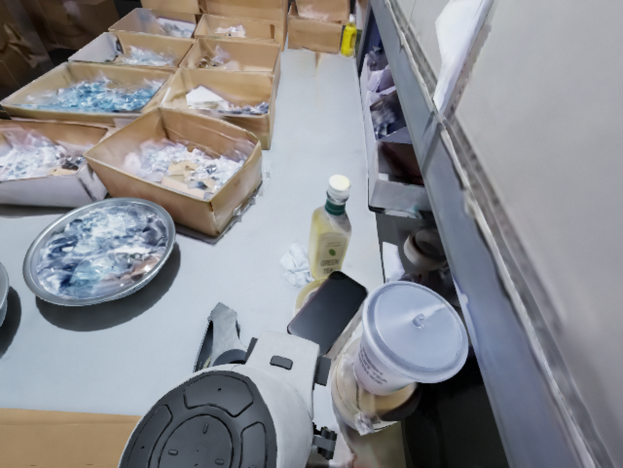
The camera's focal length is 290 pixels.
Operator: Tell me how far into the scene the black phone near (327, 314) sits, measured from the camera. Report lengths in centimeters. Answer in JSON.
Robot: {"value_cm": 52.9}
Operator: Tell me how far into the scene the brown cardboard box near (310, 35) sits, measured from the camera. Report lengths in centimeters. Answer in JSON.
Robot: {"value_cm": 140.4}
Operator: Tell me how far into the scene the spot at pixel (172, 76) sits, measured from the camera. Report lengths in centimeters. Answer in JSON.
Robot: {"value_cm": 91.5}
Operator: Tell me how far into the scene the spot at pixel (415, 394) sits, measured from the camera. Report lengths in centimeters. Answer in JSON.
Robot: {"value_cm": 39.3}
